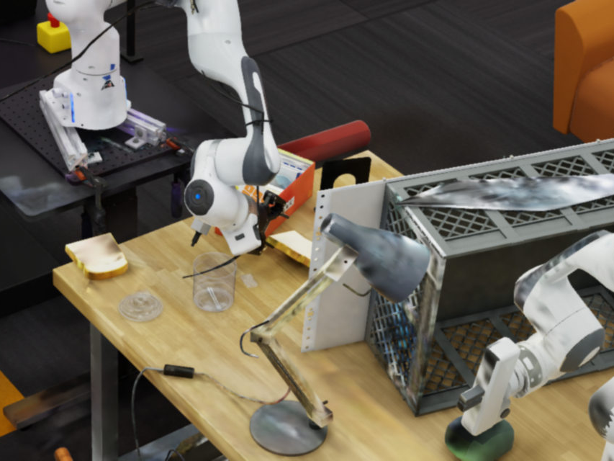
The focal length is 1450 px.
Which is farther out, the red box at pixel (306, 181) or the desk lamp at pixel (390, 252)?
The red box.
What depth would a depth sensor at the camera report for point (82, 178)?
3.32 m.
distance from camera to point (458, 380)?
2.92 m.
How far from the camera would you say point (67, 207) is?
3.27 m.
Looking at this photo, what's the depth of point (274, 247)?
3.24 m.
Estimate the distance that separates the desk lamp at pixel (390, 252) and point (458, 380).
0.55 m.
